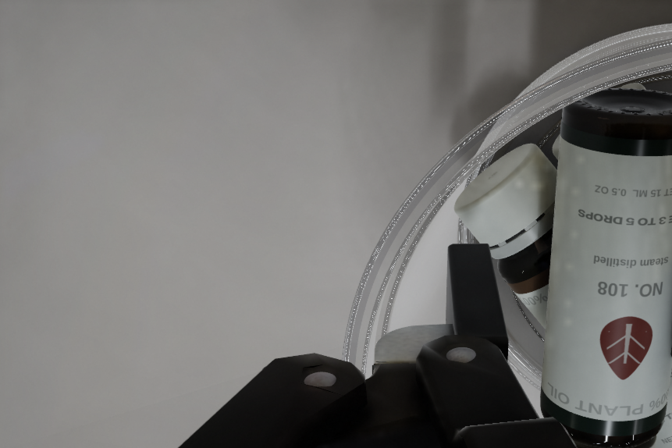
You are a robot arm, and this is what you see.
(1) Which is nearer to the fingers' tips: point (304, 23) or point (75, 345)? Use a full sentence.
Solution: Considering point (304, 23) and point (75, 345), the one nearest the gripper tips turns out to be point (304, 23).
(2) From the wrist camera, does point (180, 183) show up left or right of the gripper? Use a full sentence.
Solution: In the photo, point (180, 183) is found to the left of the gripper.
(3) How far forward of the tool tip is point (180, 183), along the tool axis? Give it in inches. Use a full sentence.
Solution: Depth-wise, along the approach, point (180, 183) lies in front of the fingers by 2 inches.
